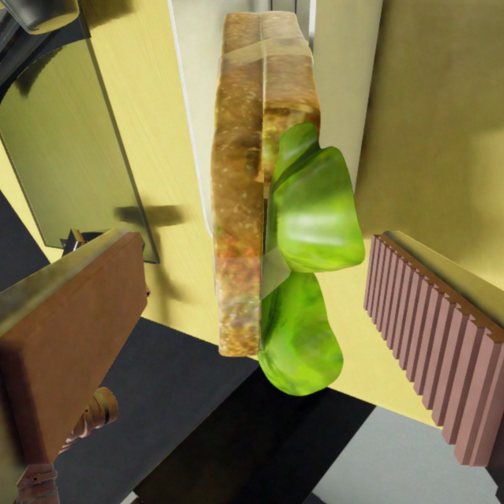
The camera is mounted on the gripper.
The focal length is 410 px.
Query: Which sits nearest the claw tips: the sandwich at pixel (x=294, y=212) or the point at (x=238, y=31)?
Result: The sandwich at pixel (x=294, y=212).
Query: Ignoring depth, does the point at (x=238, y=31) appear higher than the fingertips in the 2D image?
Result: Yes.
